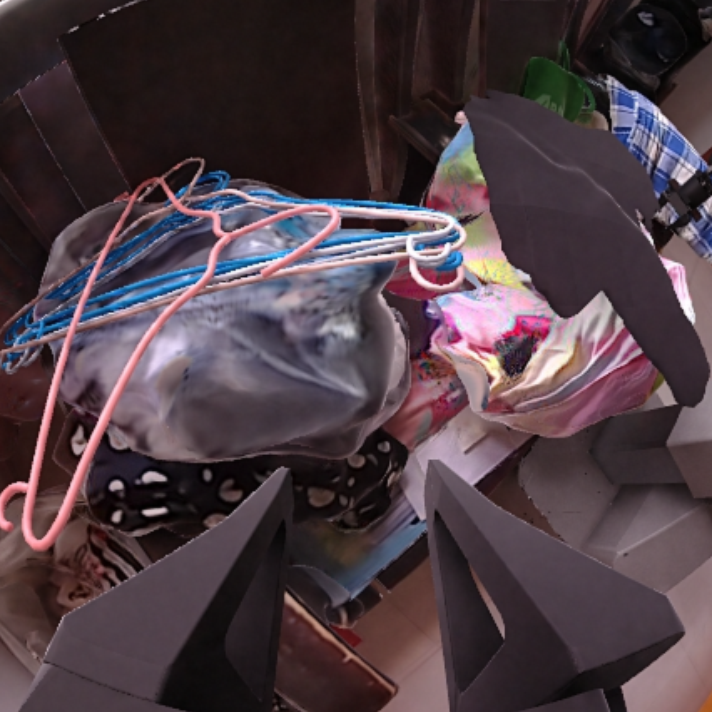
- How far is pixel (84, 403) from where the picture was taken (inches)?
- About 10.7 inches
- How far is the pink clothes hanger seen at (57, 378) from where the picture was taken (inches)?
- About 7.5 inches
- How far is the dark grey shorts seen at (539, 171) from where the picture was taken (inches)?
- About 16.2 inches
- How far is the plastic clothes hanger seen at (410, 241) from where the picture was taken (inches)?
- About 9.0 inches
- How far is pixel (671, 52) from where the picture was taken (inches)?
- About 27.7 inches
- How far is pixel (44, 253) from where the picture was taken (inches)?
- About 12.3 inches
